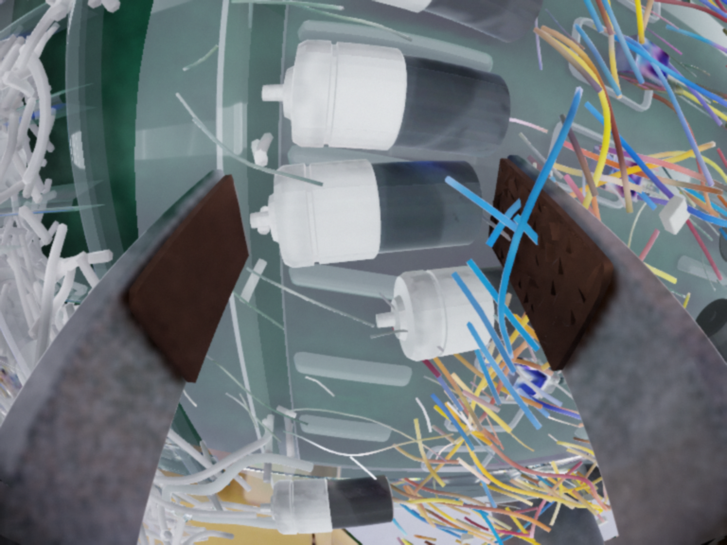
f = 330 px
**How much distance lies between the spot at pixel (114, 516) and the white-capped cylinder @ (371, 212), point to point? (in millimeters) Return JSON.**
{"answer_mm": 77}

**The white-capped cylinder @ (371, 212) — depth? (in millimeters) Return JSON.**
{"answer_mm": 75}

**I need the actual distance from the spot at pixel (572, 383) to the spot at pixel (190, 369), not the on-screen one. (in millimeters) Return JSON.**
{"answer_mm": 72}

